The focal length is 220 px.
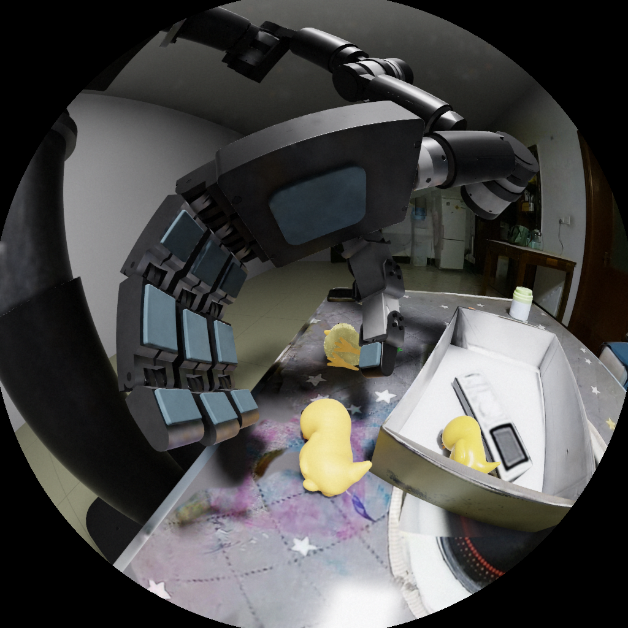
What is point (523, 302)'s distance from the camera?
1.196 ft

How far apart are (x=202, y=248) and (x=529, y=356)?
1.423 feet

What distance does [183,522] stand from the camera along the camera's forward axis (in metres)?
0.103

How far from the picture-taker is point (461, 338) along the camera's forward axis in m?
0.314

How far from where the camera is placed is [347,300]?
0.550 metres

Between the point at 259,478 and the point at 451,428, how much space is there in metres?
0.181

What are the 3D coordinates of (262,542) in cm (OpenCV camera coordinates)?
(-3.9, 17.2, 10.0)

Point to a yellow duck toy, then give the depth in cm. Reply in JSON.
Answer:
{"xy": [326, 431], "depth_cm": 16.2}

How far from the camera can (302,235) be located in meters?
0.147

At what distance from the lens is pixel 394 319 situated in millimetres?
165

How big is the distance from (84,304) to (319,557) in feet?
1.050

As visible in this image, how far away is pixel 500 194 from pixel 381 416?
11.27 inches

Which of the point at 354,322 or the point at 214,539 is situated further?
the point at 354,322

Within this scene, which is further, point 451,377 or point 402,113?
point 451,377

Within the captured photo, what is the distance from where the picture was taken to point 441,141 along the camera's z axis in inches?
4.44

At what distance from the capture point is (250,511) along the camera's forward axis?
12.6cm

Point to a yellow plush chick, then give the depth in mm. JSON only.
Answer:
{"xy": [341, 350], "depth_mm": 276}

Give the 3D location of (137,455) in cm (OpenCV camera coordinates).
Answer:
(-22.0, 17.6, 17.3)

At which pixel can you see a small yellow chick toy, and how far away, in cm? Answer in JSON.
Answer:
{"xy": [454, 438], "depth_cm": 14.9}

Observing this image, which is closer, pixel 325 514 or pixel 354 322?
pixel 325 514
